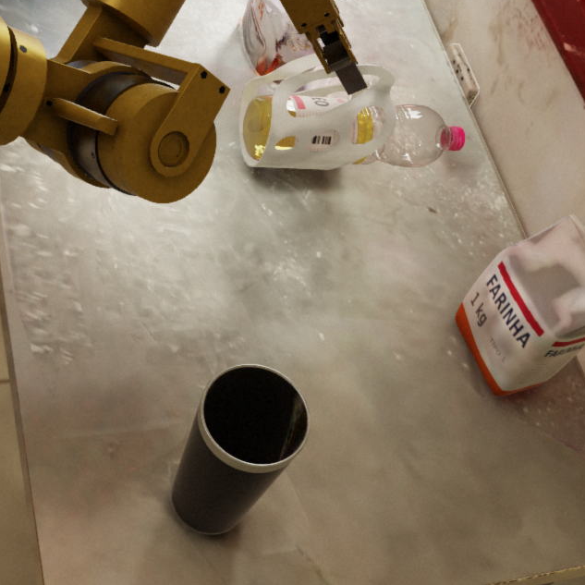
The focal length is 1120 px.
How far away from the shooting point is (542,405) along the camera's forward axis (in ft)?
3.835

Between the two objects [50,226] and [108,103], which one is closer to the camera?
[108,103]

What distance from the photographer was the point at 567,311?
1054mm

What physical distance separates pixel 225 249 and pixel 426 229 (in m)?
0.241

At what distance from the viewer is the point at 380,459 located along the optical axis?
3.541 feet

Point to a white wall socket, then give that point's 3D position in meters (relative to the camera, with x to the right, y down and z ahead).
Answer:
[457,49], at (0.210, -0.310, 1.418)

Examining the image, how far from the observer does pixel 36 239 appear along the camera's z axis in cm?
110.3

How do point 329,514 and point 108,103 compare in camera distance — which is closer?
point 108,103

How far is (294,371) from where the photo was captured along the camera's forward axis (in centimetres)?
110.5

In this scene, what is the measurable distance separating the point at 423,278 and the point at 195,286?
10.10 inches

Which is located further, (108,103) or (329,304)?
(329,304)

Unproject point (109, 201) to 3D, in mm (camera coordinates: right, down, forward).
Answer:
(-189, -95, 1153)

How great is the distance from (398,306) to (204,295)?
0.210 metres

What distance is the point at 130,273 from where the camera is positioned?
1.113 m

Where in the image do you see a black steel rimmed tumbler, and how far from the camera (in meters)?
(210, 478), 0.888 meters

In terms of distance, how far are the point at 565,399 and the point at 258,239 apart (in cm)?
36.3

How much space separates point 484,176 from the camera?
4.357 feet

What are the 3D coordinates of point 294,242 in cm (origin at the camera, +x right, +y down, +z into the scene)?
(0.2, -5.3, 119.2)

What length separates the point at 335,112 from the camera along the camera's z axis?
1169 millimetres
